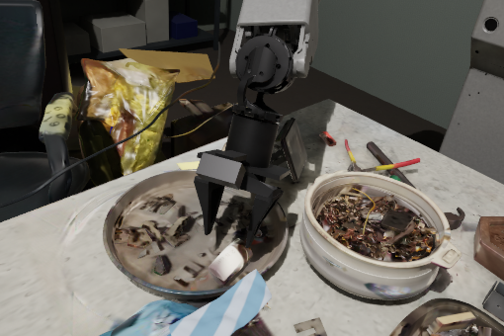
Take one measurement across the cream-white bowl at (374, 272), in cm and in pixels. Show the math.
Real span ~ 19.6 cm
Edges: (300, 224), (459, 250)
Span in pixels = sqrt((459 - 300)**2 + (250 - 224)**2) = 161 px
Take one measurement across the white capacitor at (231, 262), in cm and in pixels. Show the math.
Real span ~ 3.1 cm
Edges: (221, 252), (239, 270)
Span in pixels = sqrt((239 - 221)**2 + (270 - 252)**2) = 25 px
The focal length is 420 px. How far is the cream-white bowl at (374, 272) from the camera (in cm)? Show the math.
Depth = focal length * real span / span in pixels = 420 * 19.6 / 161 = 51.1 cm
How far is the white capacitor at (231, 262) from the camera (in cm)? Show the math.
Depth = focal length * real span / span in pixels = 420 * 3.1 / 25 = 52.1 cm
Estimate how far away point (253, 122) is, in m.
0.484
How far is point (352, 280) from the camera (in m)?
0.499
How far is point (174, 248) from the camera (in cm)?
55.5
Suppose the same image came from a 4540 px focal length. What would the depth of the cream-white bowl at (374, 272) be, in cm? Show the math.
Depth = focal length * real span / span in pixels = 4540 * 19.6 / 161 = 552.7 cm
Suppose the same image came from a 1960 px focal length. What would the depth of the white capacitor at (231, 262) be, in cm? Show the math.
Depth = focal length * real span / span in pixels = 1960 * 3.1 / 25 = 243.0 cm
